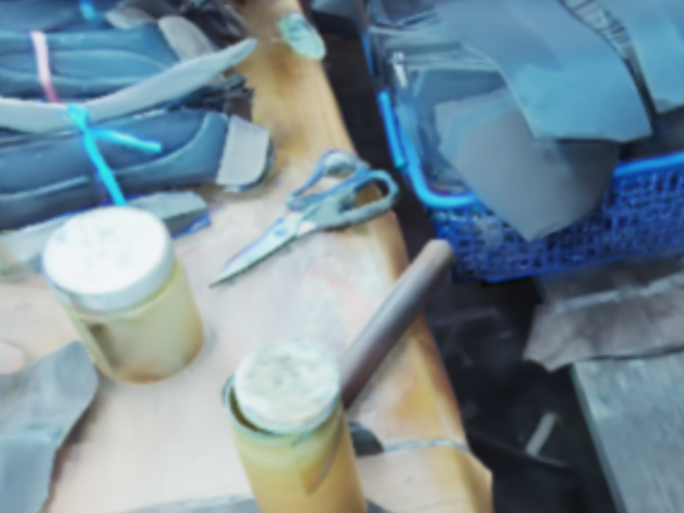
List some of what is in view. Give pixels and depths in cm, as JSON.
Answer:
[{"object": "orange-yellow glue jar", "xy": [306, 507], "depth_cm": 53.0}]

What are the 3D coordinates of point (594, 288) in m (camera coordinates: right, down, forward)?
(0.304, 0.039, 1.107)

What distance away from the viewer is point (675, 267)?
1.112 meters

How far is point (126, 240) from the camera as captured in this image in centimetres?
65.6

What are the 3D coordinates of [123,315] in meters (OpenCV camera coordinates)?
(-0.143, 0.040, 0.646)

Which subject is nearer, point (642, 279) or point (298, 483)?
point (298, 483)

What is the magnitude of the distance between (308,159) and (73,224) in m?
0.264

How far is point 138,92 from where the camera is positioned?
0.852 m

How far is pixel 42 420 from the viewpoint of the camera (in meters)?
0.660

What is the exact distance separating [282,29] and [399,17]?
0.319 metres

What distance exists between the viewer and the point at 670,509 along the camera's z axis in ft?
2.917

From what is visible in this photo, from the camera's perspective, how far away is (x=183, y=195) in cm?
82.7

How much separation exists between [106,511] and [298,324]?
19.3 centimetres

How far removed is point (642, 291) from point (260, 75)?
49.8 cm

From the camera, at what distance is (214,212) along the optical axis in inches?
32.89

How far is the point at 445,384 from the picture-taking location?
70.3 centimetres

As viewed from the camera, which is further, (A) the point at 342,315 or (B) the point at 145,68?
(B) the point at 145,68
